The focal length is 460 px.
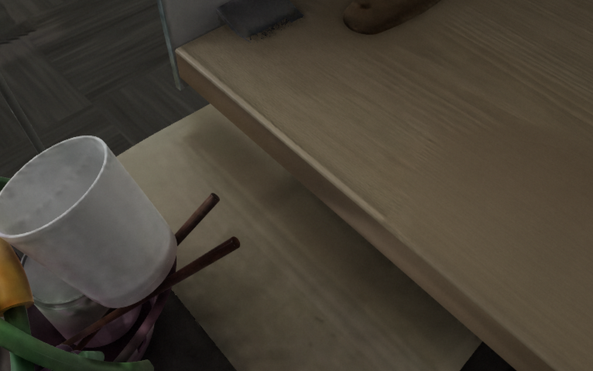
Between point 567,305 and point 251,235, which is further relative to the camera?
point 251,235

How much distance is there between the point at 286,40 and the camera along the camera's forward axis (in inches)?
14.12

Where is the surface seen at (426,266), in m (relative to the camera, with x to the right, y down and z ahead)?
(0.072, 0.045, 0.256)

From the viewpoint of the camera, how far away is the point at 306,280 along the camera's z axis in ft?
1.274

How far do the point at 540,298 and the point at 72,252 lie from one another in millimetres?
242

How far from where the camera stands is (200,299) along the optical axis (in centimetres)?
37.2

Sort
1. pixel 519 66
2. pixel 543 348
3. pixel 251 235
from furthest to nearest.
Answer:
pixel 251 235
pixel 519 66
pixel 543 348

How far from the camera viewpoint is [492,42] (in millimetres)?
373

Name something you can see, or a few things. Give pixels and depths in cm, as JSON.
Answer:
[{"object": "white cup", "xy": [80, 190], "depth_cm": 27.7}, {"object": "gray small block", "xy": [270, 1], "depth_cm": 37.8}, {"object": "chopstick", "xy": [194, 266], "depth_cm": 26.2}, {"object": "brown wooden utensil", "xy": [376, 4], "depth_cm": 38.8}]

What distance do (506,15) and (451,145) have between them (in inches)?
6.61

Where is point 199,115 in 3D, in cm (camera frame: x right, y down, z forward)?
(-10.6, -7.6, 49.3)

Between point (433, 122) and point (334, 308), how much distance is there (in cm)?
16.8

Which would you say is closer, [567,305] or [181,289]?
[567,305]

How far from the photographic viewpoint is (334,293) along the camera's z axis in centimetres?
38.3

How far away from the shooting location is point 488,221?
0.271 m

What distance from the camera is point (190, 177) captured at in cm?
44.4

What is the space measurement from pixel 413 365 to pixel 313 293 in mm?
94

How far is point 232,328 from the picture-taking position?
35.9 centimetres
